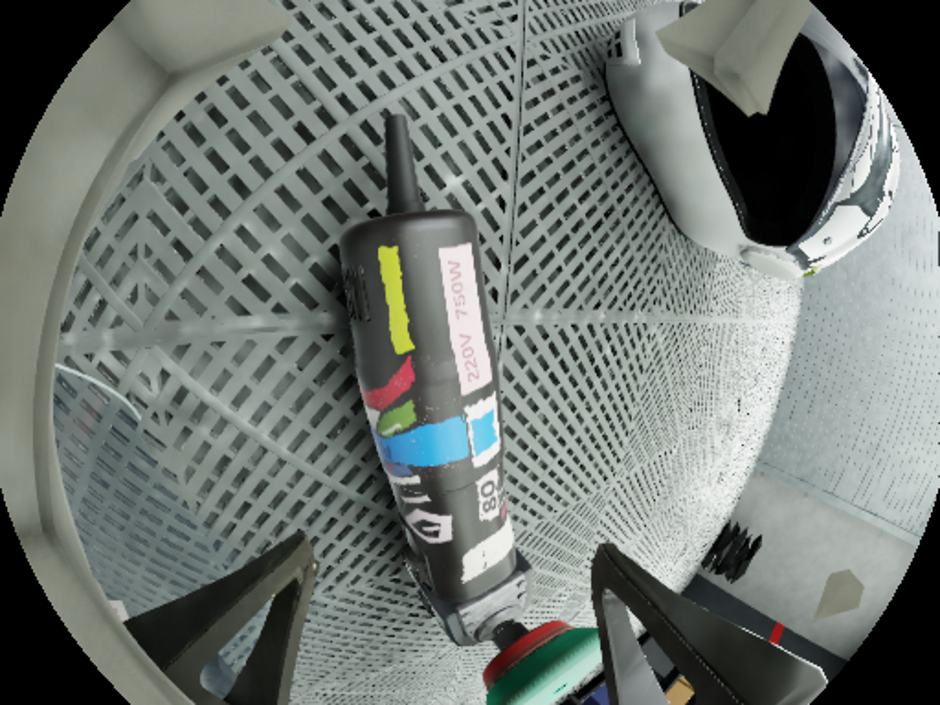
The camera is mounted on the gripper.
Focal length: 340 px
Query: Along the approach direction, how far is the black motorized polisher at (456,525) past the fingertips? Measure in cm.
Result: Approximately 5.1 cm
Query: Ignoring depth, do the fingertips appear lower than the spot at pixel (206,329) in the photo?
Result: Yes
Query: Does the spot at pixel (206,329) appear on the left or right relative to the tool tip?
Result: Left
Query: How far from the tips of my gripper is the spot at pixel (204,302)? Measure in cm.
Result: Approximately 14.7 cm
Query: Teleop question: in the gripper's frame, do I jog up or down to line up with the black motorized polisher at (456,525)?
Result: Down
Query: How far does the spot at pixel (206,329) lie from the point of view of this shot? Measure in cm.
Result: Approximately 12.2 cm
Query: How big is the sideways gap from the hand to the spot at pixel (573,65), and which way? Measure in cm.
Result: Right 8.5 cm
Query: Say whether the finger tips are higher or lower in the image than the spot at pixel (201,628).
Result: Higher
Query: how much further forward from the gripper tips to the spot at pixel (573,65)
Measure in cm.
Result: Approximately 17.7 cm
